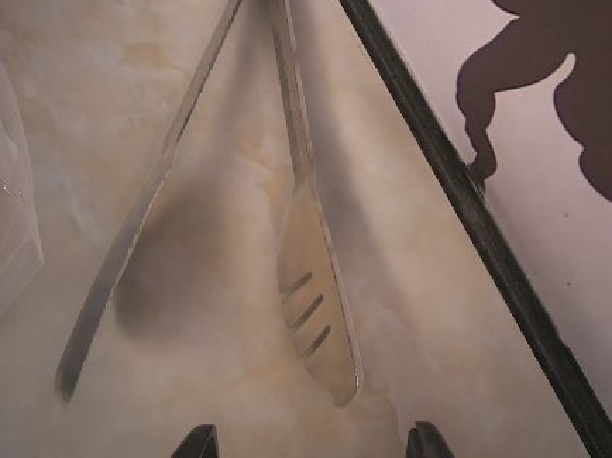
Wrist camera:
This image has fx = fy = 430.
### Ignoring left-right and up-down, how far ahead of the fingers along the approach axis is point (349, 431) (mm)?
60 mm

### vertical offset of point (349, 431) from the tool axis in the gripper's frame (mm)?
down by 77 mm

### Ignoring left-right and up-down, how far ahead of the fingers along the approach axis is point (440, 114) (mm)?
212 mm

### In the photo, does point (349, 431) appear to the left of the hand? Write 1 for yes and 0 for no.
0

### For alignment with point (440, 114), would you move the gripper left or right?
right

